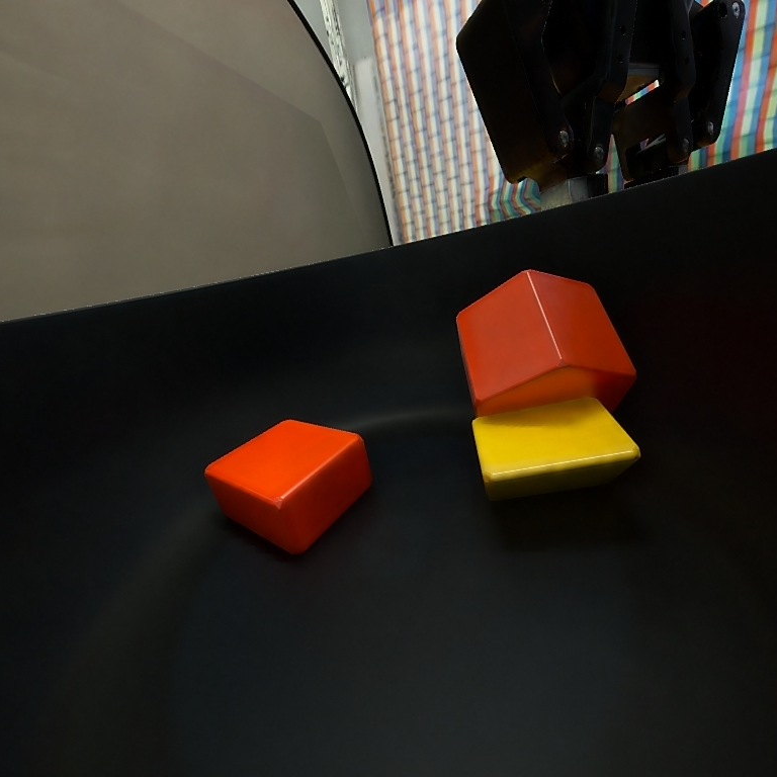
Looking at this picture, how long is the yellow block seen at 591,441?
Roughly 1.1 inches.
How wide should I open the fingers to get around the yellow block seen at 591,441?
Probably around 0.8 inches.
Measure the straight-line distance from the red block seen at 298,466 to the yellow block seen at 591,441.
They're about 2.5 inches apart.
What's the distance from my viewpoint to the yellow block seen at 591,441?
Roughly 2.5 inches.
